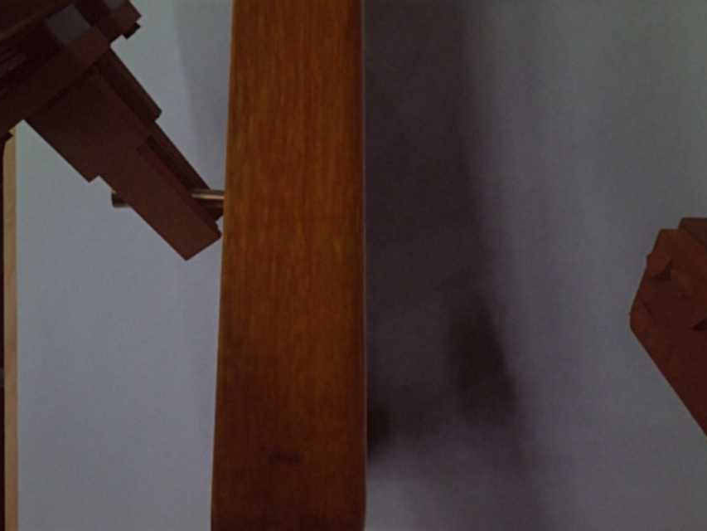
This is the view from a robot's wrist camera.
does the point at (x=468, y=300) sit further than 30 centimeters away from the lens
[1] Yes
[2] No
2
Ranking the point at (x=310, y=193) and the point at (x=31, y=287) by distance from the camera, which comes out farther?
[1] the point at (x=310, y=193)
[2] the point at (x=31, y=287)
2
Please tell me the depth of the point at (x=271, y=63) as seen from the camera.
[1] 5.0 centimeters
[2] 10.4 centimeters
2
